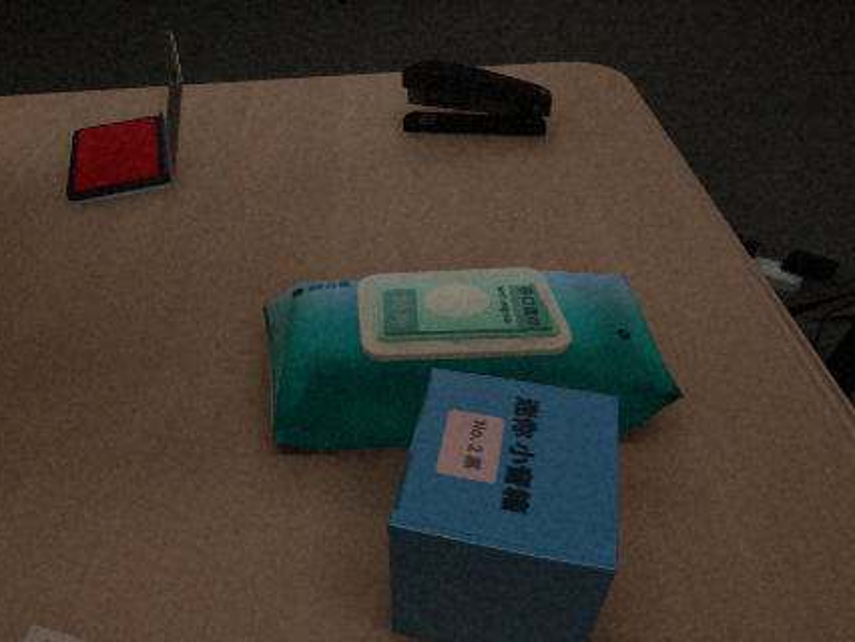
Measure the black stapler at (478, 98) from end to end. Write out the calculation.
Physical size ~ 11.6 cm
Edge pixels: (407, 96), (551, 101)
Size in the image = sqrt((551 - 407)**2 + (101 - 96)**2) = 144 px
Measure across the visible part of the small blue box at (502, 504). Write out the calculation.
Physical size ~ 7.0 cm
Edge pixels: (393, 504), (617, 504)
Size in the image = 617 - 393 = 224 px
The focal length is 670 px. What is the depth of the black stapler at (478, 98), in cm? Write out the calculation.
Distance = focal length * physical size / size in the image = 670 * 11.6 / 144 = 54.0 cm
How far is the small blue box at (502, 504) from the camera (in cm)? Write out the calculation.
Distance = focal length * physical size / size in the image = 670 * 7.0 / 224 = 20.9 cm
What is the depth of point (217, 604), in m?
0.282
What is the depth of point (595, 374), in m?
0.305
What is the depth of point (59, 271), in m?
0.470
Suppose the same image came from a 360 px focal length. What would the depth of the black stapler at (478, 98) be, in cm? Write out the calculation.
Distance = focal length * physical size / size in the image = 360 * 11.6 / 144 = 29.0 cm
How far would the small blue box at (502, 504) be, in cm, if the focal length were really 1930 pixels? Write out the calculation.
Distance = focal length * physical size / size in the image = 1930 * 7.0 / 224 = 60.3 cm
